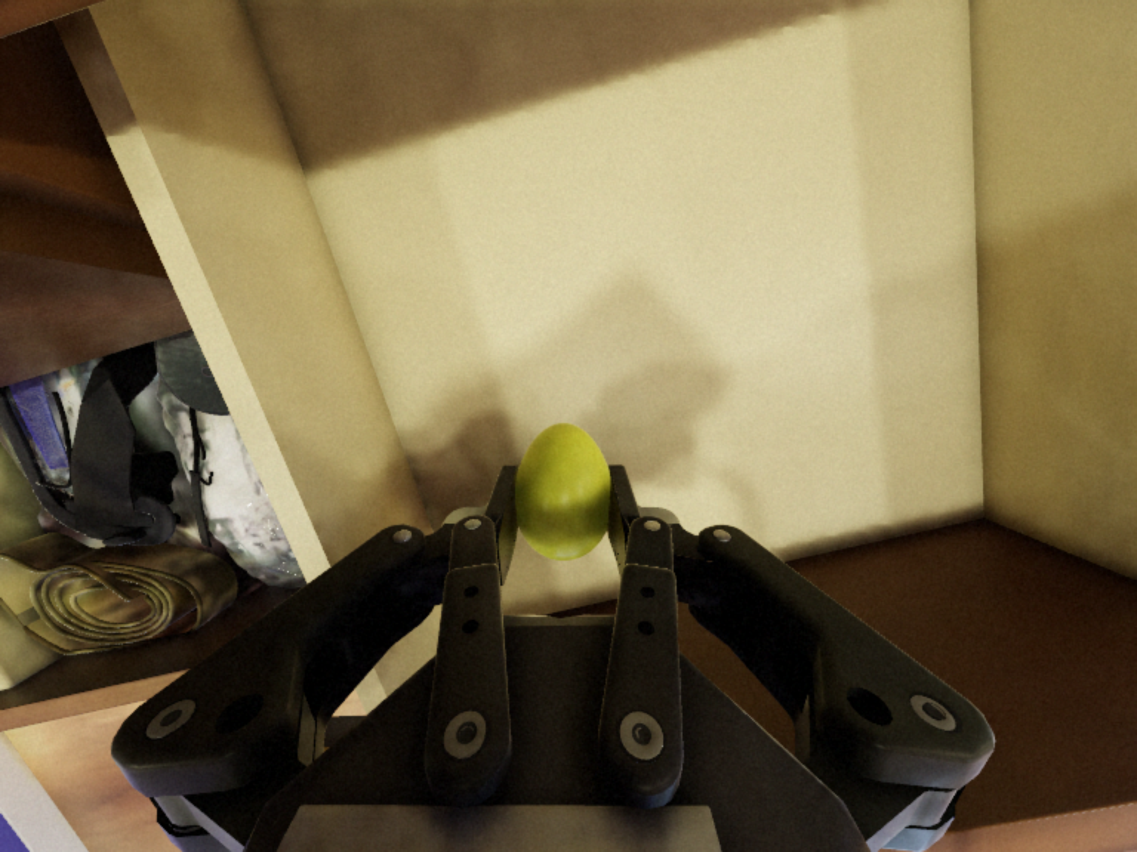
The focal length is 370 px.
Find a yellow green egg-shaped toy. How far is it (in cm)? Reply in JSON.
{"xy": [561, 506], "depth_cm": 12.6}
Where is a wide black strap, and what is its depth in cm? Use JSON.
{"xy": [110, 462], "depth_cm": 24.5}
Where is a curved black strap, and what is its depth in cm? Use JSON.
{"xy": [64, 514], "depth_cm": 27.0}
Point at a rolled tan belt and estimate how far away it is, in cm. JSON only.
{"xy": [107, 590], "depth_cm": 28.9}
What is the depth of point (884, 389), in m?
0.18
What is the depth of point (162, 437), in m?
0.28
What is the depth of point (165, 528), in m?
0.27
